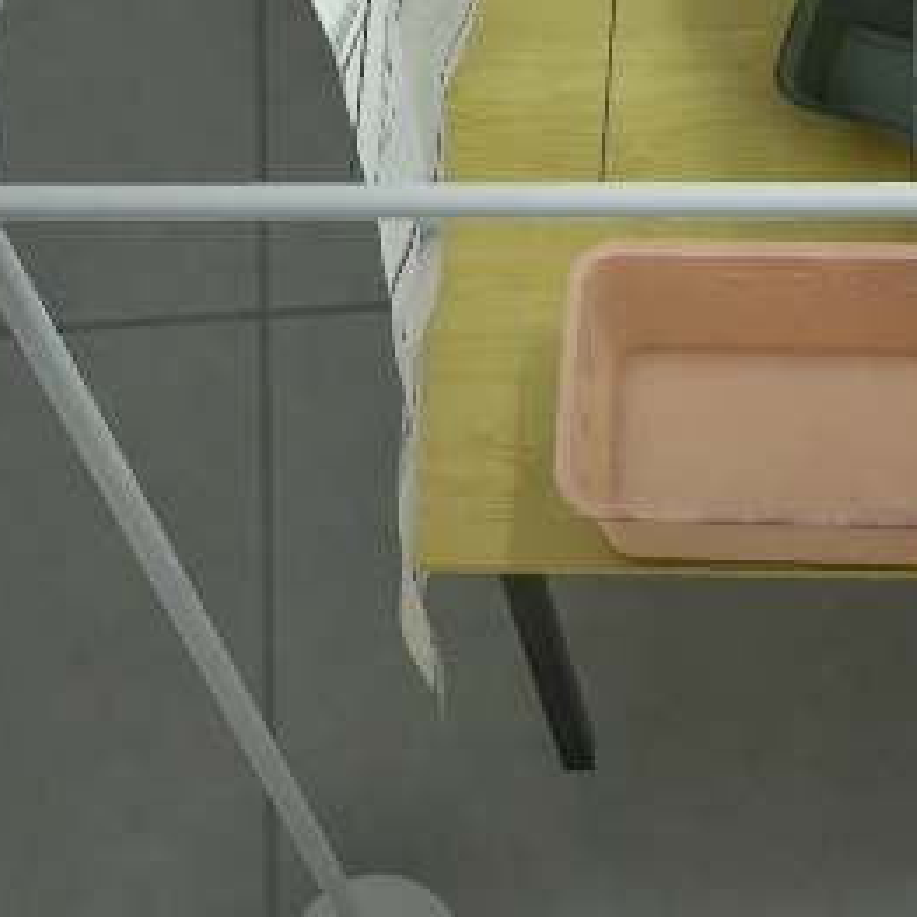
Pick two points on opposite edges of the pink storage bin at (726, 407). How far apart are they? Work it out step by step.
Physical size ≈ 25.5 cm
Opposite edges: (765, 559), (771, 242)
Size in pixels = sqrt((771 - 765)^2 + (559 - 242)^2) = 317 px
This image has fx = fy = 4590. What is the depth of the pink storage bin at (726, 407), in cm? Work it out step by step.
Distance = focal length * physical size / size in pixels = 4590 * 25.5 / 317 = 369.2 cm
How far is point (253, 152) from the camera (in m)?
4.670
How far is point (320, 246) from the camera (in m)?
4.620
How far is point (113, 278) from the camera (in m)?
4.640
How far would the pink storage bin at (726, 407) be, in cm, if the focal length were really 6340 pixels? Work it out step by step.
Distance = focal length * physical size / size in pixels = 6340 * 25.5 / 317 = 510.0 cm
